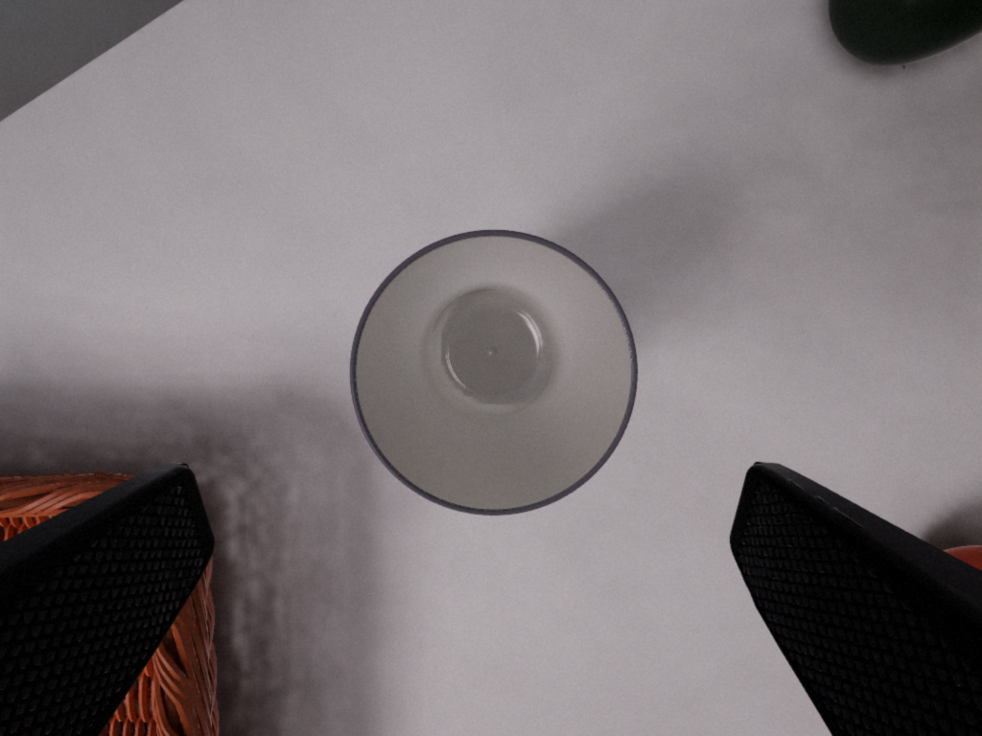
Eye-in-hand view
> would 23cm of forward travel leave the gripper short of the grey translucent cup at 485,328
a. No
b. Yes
a
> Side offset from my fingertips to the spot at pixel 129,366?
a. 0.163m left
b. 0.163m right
a
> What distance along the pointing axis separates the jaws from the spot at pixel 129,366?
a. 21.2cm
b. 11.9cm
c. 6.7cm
b
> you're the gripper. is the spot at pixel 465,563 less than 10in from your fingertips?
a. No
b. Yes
b
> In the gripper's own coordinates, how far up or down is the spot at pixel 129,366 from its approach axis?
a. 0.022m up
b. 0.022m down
b
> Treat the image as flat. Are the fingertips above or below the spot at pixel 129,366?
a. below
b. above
a
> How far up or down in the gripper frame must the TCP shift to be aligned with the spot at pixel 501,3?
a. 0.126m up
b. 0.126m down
a
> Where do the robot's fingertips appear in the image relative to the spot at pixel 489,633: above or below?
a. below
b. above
b
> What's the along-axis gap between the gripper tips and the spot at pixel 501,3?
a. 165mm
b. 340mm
a
